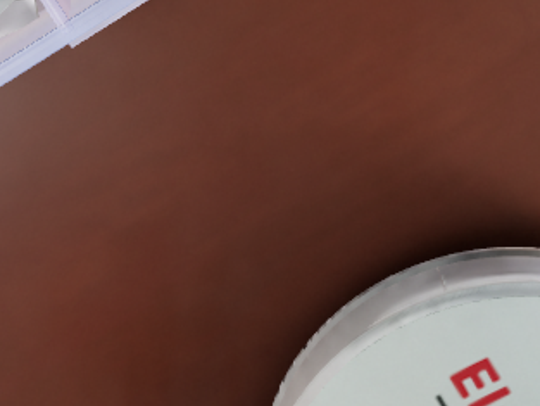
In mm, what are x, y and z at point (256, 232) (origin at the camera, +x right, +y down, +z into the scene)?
(-2, 4, 179)

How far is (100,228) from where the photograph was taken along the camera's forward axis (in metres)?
0.176

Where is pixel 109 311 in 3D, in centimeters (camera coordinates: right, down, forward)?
(-2.2, 1.5, 18.0)

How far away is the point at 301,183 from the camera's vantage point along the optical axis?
0.582 ft

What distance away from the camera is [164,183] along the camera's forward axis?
17.5cm

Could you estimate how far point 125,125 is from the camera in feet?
0.564

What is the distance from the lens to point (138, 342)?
0.598 ft

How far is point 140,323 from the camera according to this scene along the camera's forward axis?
181mm

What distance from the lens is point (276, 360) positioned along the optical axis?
186mm

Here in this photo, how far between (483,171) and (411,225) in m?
0.012

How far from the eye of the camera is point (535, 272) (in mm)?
173

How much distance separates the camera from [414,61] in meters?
0.174

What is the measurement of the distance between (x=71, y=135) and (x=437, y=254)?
52 millimetres

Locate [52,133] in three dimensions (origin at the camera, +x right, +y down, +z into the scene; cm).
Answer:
(-2.8, -0.9, 17.1)
